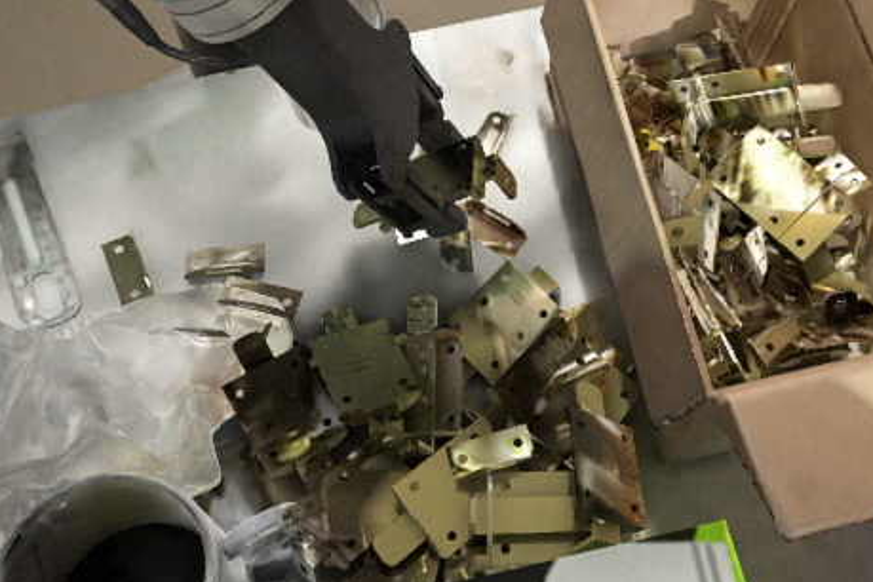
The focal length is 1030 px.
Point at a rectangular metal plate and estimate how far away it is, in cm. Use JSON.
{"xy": [763, 175], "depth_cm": 51.9}
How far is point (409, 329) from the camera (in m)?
0.521
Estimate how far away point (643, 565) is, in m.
0.417
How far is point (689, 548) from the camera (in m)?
0.423
